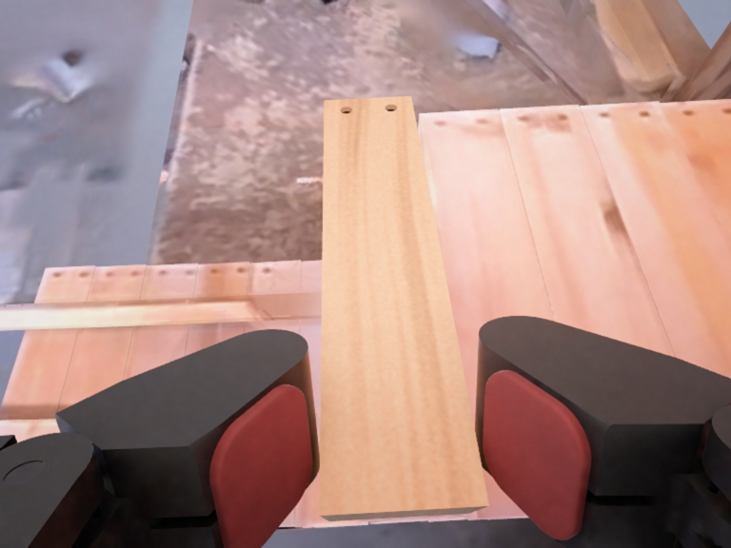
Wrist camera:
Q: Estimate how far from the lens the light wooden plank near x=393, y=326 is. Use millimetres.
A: The light wooden plank near x=393, y=326 sits about 145 millimeters away.
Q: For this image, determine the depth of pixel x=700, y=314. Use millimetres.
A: Roughly 179 millimeters from the viewpoint.
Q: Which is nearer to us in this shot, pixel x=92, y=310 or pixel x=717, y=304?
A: Going with pixel x=717, y=304.
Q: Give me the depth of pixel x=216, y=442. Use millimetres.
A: Maybe 92 millimeters.
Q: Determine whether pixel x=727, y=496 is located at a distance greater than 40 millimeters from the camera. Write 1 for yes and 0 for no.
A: 1
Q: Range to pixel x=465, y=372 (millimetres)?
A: I'd estimate 171 millimeters.
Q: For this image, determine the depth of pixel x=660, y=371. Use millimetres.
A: Maybe 102 millimeters.
